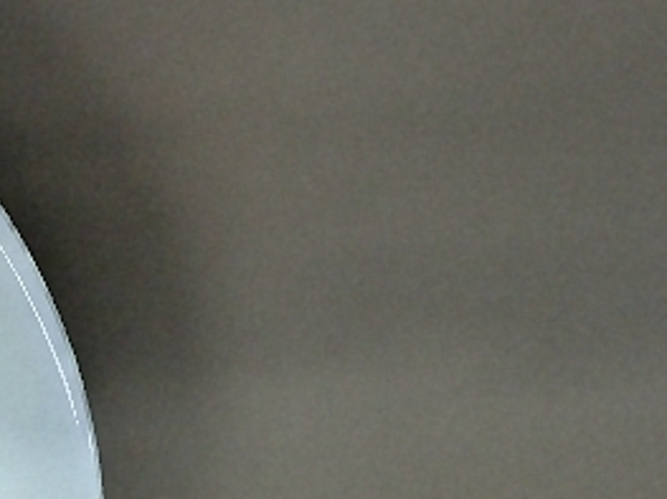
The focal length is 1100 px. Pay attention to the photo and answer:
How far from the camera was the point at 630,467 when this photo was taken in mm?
226

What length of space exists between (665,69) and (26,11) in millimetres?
119

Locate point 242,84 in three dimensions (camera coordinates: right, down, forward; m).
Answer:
(-0.018, -0.032, 0.214)

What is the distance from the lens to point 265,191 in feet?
0.72

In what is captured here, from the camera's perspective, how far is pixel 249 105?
21.5 centimetres

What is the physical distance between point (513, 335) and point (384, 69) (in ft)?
0.19

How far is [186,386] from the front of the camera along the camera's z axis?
22.7 centimetres

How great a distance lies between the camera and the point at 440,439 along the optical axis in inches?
8.93

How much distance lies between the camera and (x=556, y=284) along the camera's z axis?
0.22 meters

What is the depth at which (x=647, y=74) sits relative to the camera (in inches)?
8.29

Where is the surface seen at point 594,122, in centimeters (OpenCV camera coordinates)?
(4.7, -2.3, 21.3)

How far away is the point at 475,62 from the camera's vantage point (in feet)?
0.69

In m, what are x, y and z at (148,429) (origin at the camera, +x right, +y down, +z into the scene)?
(-0.039, 0.038, 0.230)

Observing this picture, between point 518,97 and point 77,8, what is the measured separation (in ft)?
0.28

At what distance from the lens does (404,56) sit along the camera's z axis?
212mm
